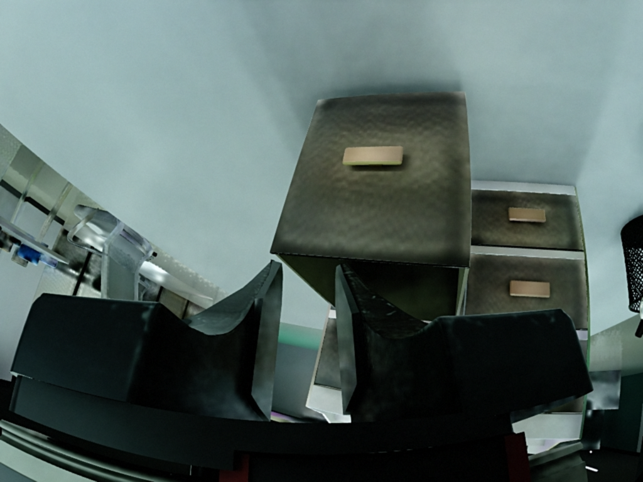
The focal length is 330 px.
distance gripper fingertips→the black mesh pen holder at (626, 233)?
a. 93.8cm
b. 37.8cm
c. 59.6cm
b
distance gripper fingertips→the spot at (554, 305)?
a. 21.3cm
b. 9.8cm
a
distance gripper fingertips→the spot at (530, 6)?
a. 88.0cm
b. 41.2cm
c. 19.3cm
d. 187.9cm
c
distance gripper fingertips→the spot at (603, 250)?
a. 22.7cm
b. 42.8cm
b
